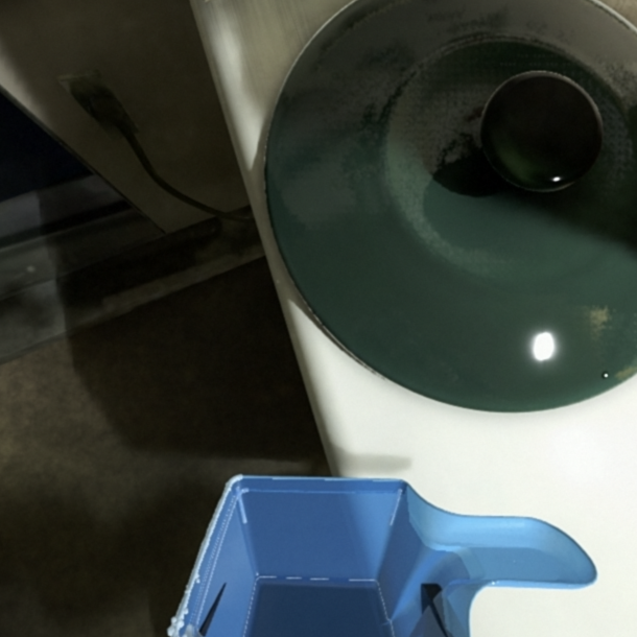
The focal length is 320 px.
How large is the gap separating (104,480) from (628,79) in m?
1.375

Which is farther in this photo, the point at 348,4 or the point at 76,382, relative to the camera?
the point at 76,382

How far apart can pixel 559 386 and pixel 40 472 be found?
1.418 meters

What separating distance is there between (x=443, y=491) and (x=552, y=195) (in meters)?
0.156

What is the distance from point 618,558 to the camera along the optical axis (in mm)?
145

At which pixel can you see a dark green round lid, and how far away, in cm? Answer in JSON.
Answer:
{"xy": [488, 238], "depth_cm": 15.4}

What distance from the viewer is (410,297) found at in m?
0.149

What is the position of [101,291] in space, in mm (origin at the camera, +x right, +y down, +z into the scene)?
(-696, -82, 1050)

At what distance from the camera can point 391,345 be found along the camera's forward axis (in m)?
0.150

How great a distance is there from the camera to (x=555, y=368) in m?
0.148

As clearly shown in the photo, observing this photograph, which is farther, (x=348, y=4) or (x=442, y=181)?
(x=348, y=4)

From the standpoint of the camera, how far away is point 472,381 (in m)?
0.148

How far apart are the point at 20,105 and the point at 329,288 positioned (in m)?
0.702

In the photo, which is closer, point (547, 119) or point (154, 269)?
point (547, 119)

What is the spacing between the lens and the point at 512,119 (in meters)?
0.133

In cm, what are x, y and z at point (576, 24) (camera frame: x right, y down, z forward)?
(13.8, -15.5, 17.2)

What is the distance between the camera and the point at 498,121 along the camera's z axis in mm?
133

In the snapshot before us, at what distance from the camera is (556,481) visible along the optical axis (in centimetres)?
15.0
